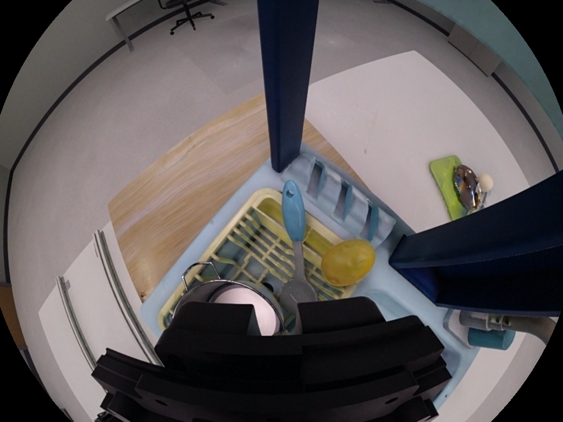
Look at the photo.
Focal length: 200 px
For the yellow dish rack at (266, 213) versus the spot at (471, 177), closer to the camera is the yellow dish rack at (266, 213).
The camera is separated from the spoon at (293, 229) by seventeen centimetres.
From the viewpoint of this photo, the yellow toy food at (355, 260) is fifteen centimetres away.
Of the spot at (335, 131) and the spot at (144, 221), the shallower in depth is the spot at (144, 221).
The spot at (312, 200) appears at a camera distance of nineteen centimetres.
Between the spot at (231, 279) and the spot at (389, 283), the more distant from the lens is the spot at (231, 279).
